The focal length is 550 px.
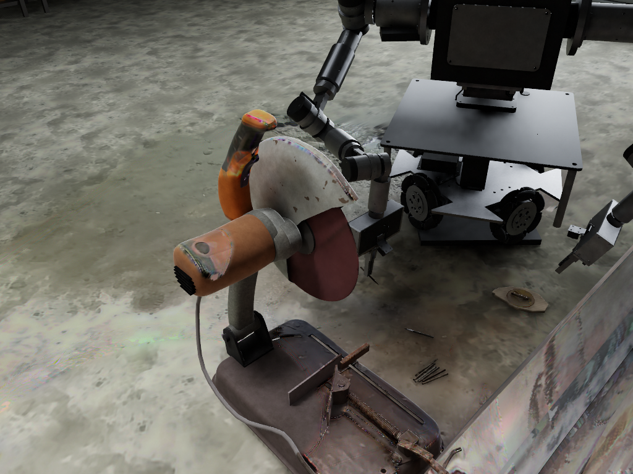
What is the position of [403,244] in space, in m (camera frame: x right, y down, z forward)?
(0.259, 0.023, 1.647)

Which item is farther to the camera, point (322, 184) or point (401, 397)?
point (401, 397)

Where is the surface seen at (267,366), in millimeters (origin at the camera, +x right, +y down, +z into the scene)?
(-105, 279, 1181)

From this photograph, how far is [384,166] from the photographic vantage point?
118.0 centimetres

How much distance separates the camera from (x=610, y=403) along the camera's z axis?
112.4cm

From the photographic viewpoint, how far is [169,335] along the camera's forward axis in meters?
1.37

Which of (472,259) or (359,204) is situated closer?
(472,259)

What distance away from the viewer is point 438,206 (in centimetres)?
158.0

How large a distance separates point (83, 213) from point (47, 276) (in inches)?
12.81

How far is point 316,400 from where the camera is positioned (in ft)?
3.64

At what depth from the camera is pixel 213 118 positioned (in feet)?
7.94

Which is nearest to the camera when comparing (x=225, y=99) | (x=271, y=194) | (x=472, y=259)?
(x=271, y=194)

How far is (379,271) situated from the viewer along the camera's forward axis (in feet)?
5.08

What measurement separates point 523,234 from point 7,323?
143.3cm

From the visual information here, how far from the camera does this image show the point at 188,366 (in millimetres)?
1288

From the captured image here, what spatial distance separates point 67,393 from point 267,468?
49.9cm

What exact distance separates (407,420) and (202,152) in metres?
1.43
